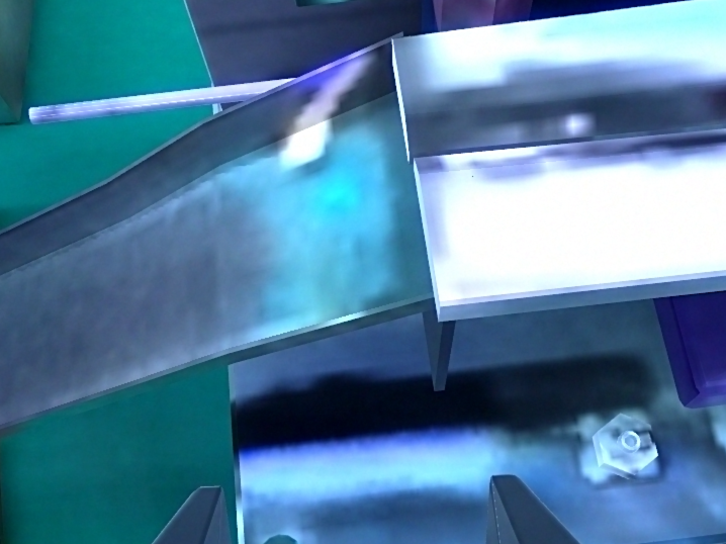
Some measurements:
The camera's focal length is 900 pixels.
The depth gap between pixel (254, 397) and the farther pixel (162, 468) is 13.7cm.
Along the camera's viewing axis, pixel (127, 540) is 38.8cm out.
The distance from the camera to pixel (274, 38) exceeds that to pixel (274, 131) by 5.0cm.
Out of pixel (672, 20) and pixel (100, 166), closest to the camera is pixel (672, 20).
